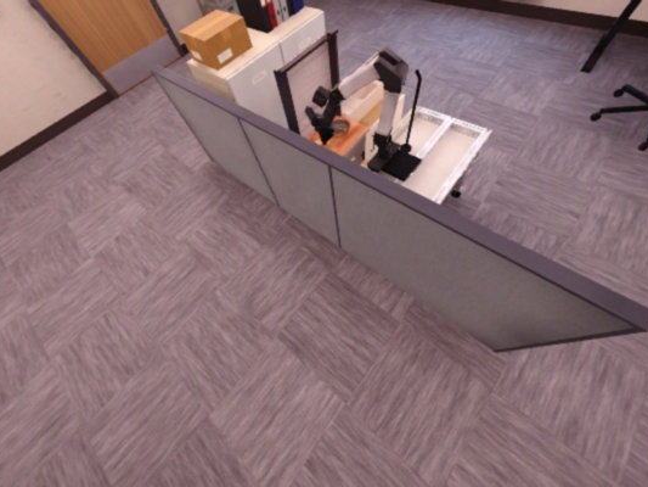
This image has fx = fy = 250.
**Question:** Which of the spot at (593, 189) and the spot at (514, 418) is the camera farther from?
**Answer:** The spot at (593, 189).

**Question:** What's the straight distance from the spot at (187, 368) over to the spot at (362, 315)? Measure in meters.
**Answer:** About 1.04 metres.

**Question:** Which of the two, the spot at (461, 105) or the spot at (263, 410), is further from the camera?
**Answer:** The spot at (461, 105).

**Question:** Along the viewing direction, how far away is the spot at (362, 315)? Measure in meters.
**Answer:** About 1.41 metres.

